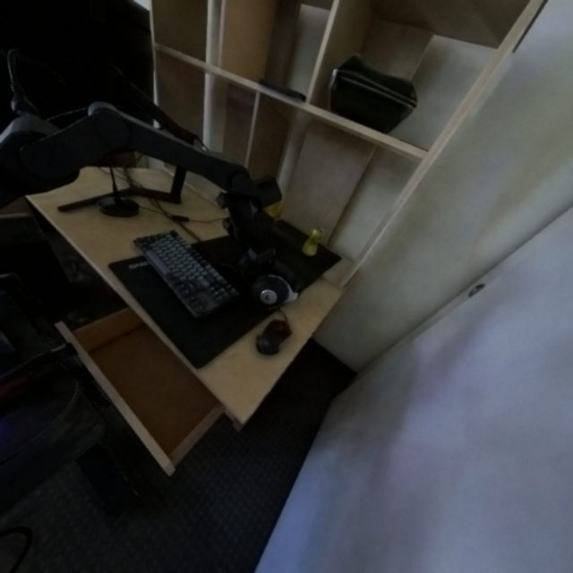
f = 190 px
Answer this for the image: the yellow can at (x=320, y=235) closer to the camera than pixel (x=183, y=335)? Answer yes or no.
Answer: no
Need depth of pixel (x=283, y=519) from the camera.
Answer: 75.2 centimeters
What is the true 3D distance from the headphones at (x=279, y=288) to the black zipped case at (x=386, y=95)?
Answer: 58.4 centimeters
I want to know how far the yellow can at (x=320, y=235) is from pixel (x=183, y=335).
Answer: 61.2 centimeters
